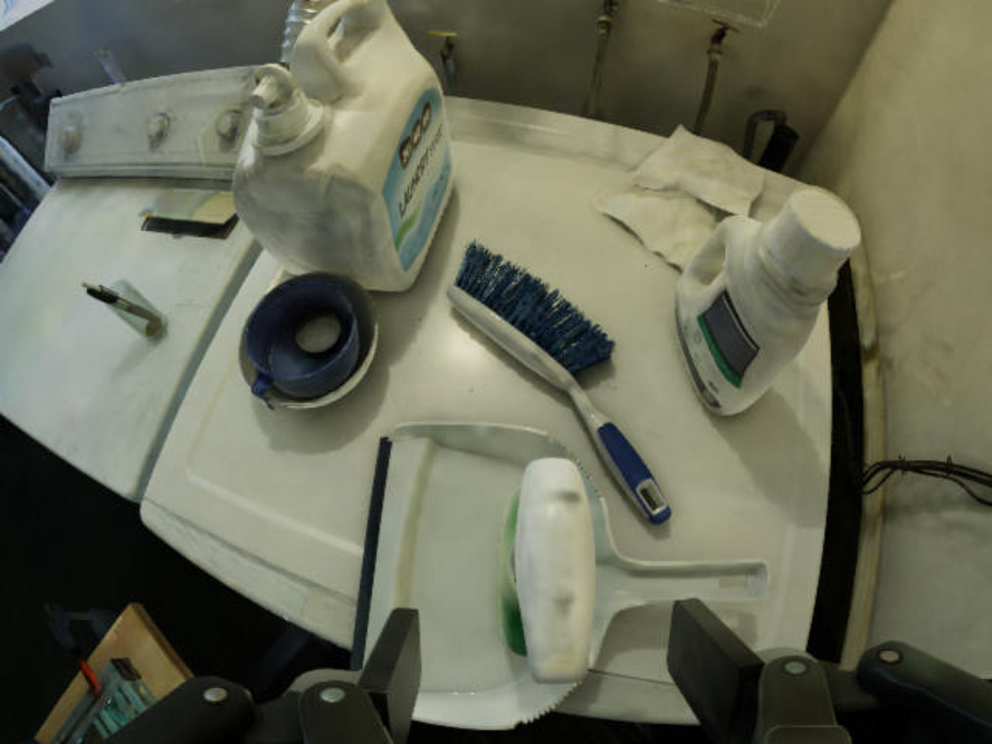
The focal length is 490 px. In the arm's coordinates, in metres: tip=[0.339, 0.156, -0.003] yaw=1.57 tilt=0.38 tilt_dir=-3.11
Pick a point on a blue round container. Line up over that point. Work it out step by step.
Blue round container: pixel (270, 321)
Spot straight below the gripper: (538, 623)
Error right in the picture ≈ -0.238 m
Error up in the picture ≈ 0.246 m
Picture right, in the arm's axes = (cos(yaw), sin(yaw)) = (cos(1.57), sin(1.57)) = (0.001, 1.000)
Picture up, in the arm's axes = (-sin(yaw), cos(yaw)) = (-1.000, 0.001)
Move = error right * picture right + error up * picture up = -0.238 * (0.001, 1.000) + 0.246 * (-1.000, 0.001) = (-0.246, -0.238) m
Target = tip + move = (0.339, 0.156) + (-0.246, -0.238) = (0.093, -0.082) m
Distance to move = sqrt((-0.246)^2 + (-0.238)^2) = 0.342 m
Lined up already (within 0.02 m)? 0.342 >= 0.02, so no
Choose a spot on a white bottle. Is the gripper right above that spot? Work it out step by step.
White bottle: pixel (741, 341)
Spot straight below the gripper: (538, 623)
Error right in the picture ≈ 0.181 m
Error up in the picture ≈ 0.182 m
Picture right, in the arm's axes = (cos(yaw), sin(yaw)) = (cos(1.57), sin(1.57)) = (0.001, 1.000)
Picture up, in the arm's axes = (-sin(yaw), cos(yaw)) = (-1.000, 0.001)
Move = error right * picture right + error up * picture up = 0.181 * (0.001, 1.000) + 0.182 * (-1.000, 0.001) = (-0.182, 0.181) m
Target = tip + move = (0.339, 0.156) + (-0.182, 0.181) = (0.157, 0.337) m
Distance to move = sqrt((-0.182)^2 + 0.181^2) = 0.257 m
Lined up (within 0.02 m)? 0.257 >= 0.02, so no
